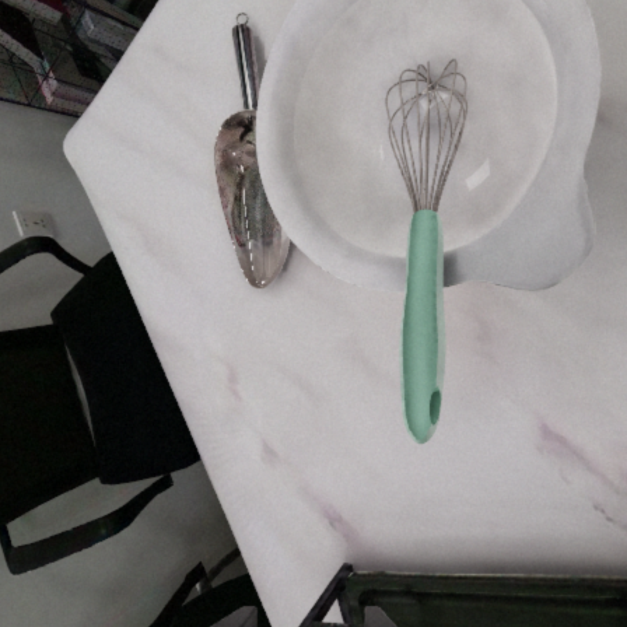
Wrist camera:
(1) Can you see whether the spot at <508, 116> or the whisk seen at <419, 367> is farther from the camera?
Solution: The spot at <508, 116> is the more distant one.
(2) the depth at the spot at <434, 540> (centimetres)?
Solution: It's 41.1 cm away.
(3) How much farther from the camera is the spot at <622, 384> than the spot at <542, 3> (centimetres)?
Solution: It's 11.2 cm farther away.
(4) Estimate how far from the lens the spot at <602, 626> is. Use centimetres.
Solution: Somewhere near 32.8 cm.
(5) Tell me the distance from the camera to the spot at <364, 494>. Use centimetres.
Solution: The depth is 45.0 cm.
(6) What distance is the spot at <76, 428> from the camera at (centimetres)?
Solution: The spot at <76, 428> sits about 115.6 cm away.
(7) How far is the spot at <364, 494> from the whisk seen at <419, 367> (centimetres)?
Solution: Around 30.2 cm.
